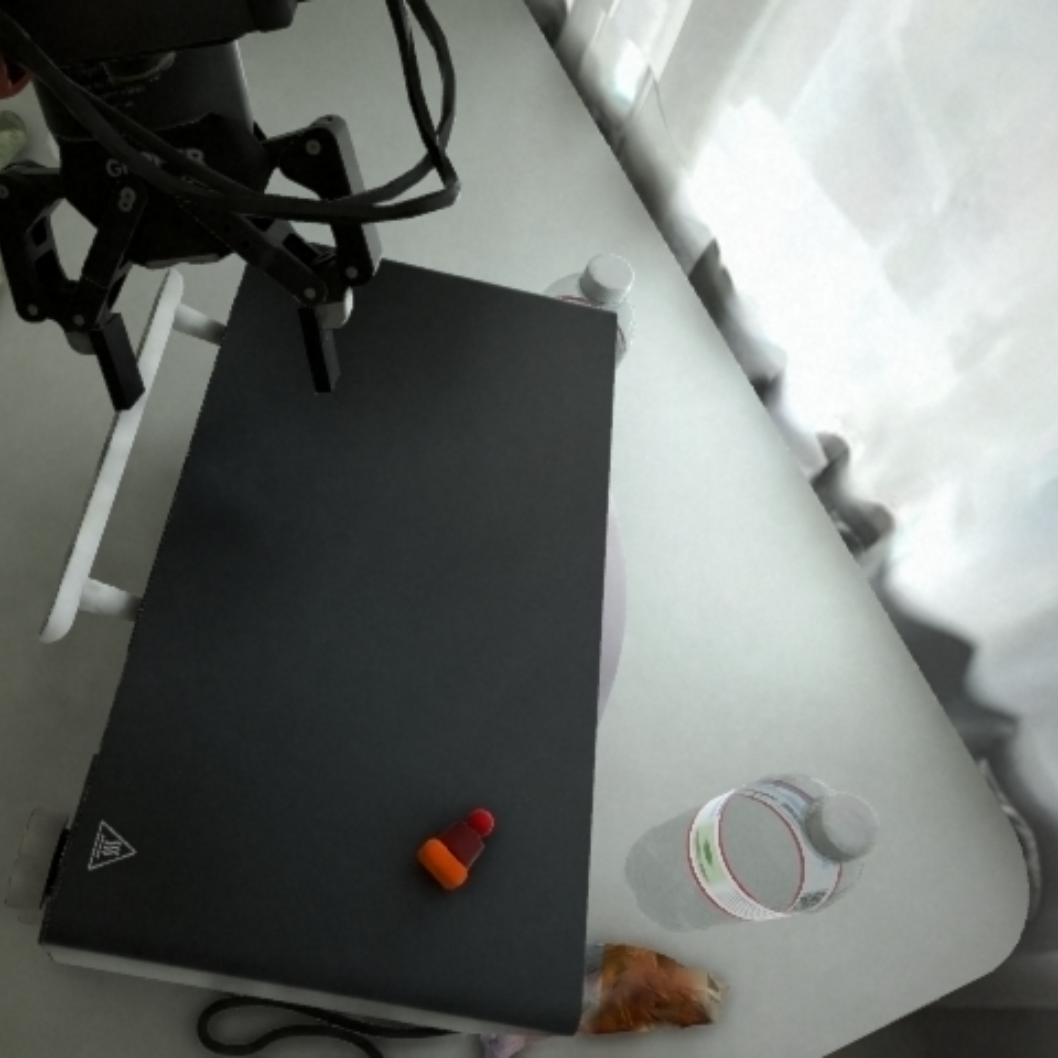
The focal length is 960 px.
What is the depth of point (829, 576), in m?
0.708
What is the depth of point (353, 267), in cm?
36.7
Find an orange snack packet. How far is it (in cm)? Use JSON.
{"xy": [618, 990], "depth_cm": 54.2}
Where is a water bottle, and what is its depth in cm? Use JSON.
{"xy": [677, 865], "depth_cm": 51.0}
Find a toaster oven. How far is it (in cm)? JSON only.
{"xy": [417, 547], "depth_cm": 43.3}
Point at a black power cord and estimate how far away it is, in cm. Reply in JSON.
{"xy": [344, 1032], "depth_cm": 50.6}
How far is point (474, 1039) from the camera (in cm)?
53.1
